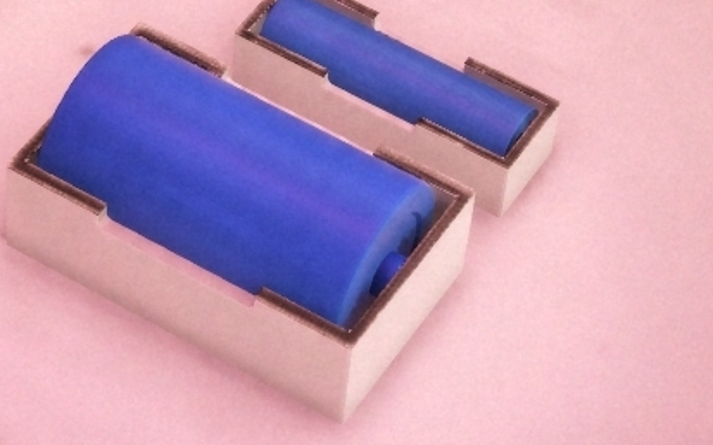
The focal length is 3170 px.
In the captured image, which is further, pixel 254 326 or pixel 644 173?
pixel 644 173

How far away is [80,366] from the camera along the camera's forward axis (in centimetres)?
51.6

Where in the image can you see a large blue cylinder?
[178,159]

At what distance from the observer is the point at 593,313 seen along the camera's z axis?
0.531 meters

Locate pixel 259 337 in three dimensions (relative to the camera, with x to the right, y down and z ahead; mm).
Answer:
(-15, 18, 508)

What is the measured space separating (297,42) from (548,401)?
0.079 meters

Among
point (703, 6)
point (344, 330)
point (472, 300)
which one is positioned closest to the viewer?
point (344, 330)

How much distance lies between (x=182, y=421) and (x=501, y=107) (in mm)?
80

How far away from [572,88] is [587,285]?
4.5 centimetres

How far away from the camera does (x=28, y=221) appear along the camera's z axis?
522 mm

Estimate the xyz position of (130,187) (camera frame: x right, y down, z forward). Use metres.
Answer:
(-0.036, -0.006, 0.509)

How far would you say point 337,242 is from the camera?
49.8 cm

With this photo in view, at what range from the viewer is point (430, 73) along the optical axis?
54.4 cm

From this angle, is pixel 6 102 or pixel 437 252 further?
pixel 6 102

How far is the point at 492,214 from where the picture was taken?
54.3cm

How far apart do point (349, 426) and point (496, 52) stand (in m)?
0.088

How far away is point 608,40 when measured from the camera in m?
0.572

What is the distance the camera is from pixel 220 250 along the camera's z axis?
505 mm
